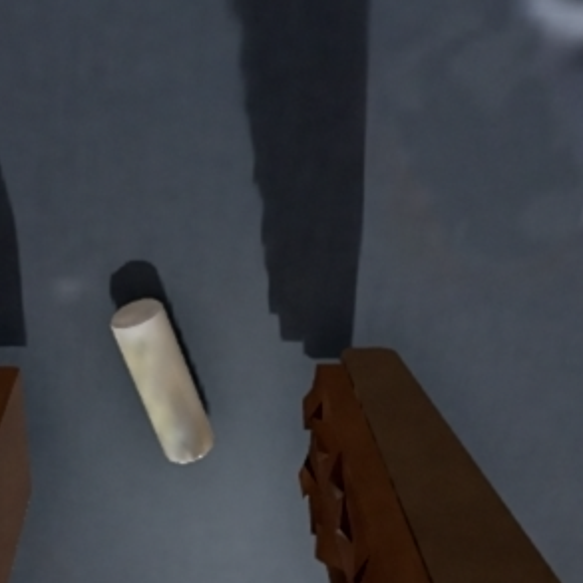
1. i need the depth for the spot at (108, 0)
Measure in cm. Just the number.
6.3
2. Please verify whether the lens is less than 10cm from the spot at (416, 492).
yes
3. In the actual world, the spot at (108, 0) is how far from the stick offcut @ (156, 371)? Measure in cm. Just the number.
3.0
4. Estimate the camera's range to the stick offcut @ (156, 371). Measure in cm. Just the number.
7.0
